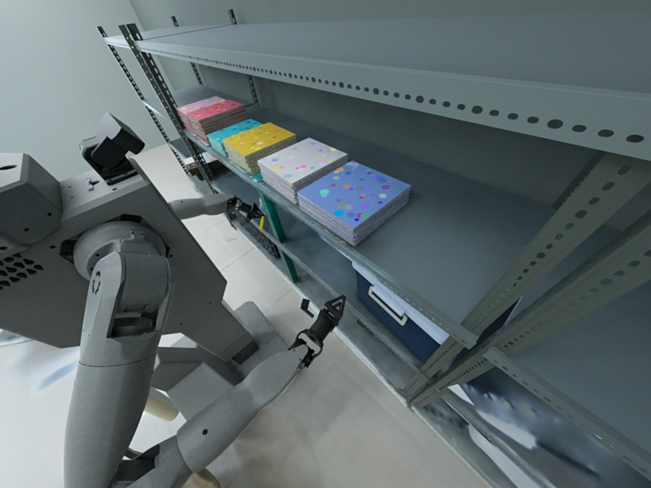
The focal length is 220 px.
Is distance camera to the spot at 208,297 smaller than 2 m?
yes
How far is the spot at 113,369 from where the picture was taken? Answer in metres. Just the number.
0.394
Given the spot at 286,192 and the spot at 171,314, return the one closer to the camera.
spot at 171,314
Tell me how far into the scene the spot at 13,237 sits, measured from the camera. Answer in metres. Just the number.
0.373
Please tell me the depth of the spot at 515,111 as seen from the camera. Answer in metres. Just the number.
0.243
